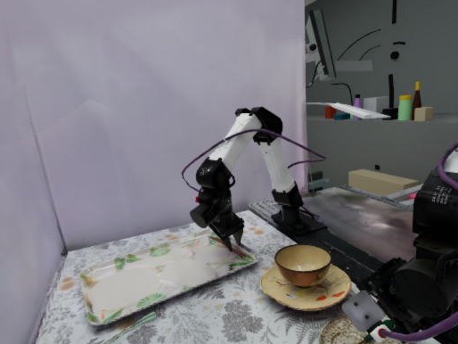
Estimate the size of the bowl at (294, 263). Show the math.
Real span ~ 12.6 cm
Edge pixels: (274, 258), (328, 271)
Span in pixels = sqrt((328 - 274)**2 + (271 - 258)**2) = 56 px
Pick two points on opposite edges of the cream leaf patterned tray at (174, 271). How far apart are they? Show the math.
Real span ~ 45.8 cm
Edge pixels: (83, 299), (245, 245)
Span in pixels = sqrt((245 - 83)**2 + (299 - 245)**2) = 171 px
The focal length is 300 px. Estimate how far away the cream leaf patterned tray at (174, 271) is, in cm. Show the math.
Distance = focal length * real span / span in pixels = 300 * 45.8 / 171 = 80.4 cm
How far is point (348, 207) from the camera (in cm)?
122.0
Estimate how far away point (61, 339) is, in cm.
64.2
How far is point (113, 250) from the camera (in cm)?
103.9
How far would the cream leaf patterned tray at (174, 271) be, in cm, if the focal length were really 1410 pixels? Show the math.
Distance = focal length * real span / span in pixels = 1410 * 45.8 / 171 = 377.6 cm
